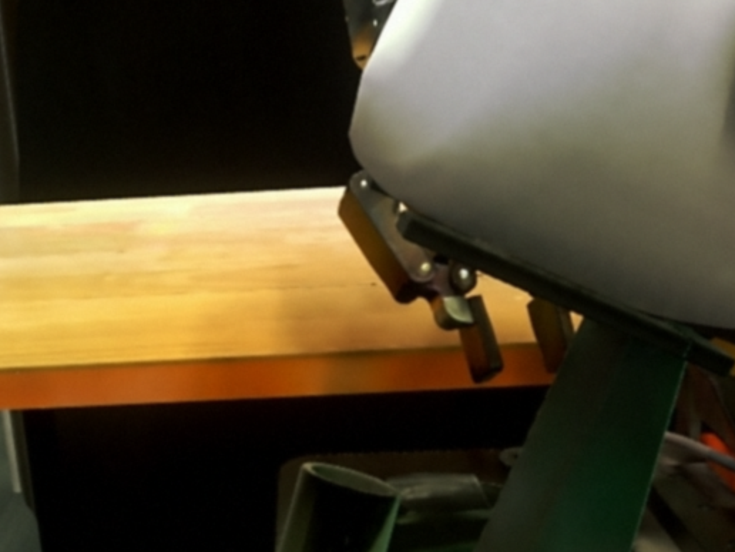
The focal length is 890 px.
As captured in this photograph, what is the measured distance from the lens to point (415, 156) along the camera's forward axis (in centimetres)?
18.8

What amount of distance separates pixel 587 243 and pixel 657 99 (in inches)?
1.20

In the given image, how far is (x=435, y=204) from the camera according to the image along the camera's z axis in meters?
0.188

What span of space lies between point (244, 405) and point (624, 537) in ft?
4.030

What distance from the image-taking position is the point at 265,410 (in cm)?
144.3

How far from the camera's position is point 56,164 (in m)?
1.289

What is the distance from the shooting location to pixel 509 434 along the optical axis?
152.0 centimetres

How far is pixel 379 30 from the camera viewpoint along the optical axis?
1.494 feet

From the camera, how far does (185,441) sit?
145.3 centimetres

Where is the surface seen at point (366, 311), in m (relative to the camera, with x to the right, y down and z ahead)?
(-0.002, 0.024, 0.597)

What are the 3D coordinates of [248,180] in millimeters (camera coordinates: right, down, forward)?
(-181, -144, 1345)

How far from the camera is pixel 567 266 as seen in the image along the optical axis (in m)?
0.191

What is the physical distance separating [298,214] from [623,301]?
745 mm

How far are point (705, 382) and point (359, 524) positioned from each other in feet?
0.607

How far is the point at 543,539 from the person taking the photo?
24.7 cm

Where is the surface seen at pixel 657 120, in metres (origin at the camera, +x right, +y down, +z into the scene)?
(0.049, -0.026, 0.162)

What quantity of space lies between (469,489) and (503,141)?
0.761 feet
